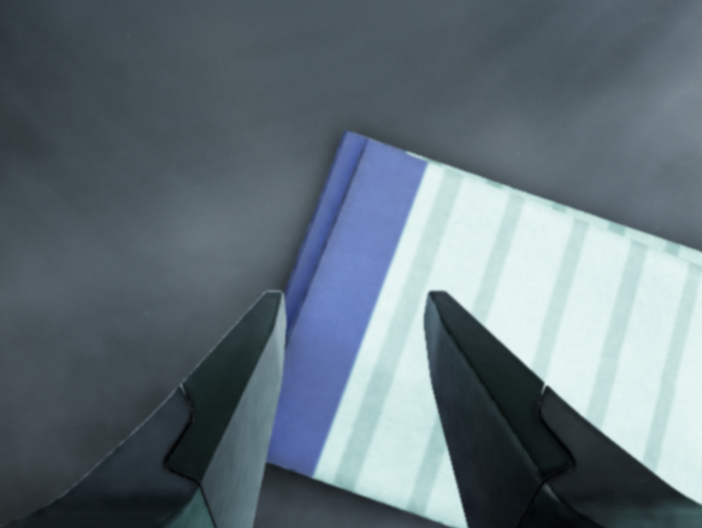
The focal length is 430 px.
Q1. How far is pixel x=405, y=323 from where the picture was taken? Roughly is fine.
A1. ~15cm

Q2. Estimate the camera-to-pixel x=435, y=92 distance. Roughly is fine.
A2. ~18cm

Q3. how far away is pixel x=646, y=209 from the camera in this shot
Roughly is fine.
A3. ~19cm

